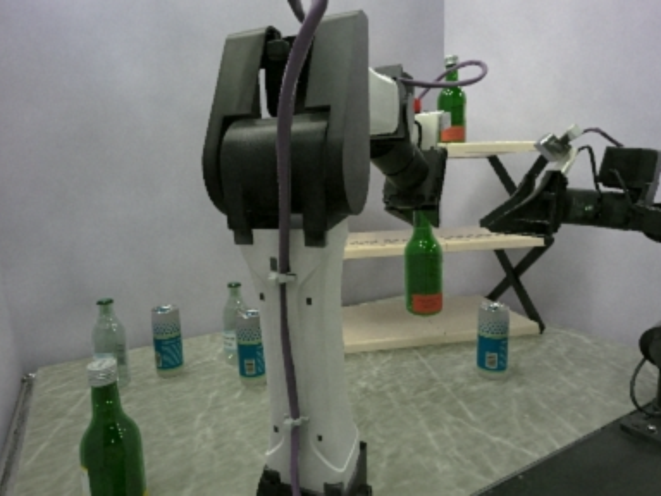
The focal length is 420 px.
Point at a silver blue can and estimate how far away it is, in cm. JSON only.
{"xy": [174, 364], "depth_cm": 81.7}
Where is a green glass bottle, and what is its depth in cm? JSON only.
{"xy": [424, 288], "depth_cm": 65.9}
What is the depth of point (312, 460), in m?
0.295
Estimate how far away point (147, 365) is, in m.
0.879
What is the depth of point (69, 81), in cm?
85.2
